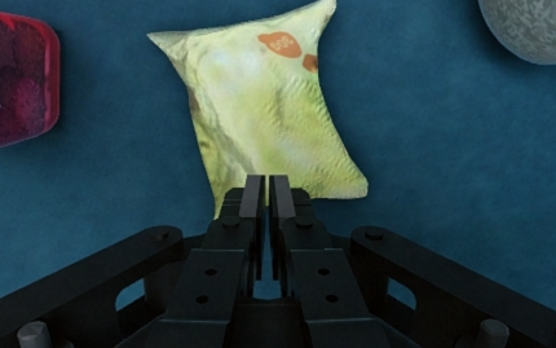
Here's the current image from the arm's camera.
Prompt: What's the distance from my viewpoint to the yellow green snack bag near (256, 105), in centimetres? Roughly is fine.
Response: 22 centimetres

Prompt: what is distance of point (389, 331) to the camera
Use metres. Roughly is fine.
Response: 0.08 metres

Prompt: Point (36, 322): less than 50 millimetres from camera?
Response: nope

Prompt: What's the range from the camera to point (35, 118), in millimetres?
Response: 219 millimetres

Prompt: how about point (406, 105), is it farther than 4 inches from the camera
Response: yep

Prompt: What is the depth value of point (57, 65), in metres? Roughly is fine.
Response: 0.24 metres

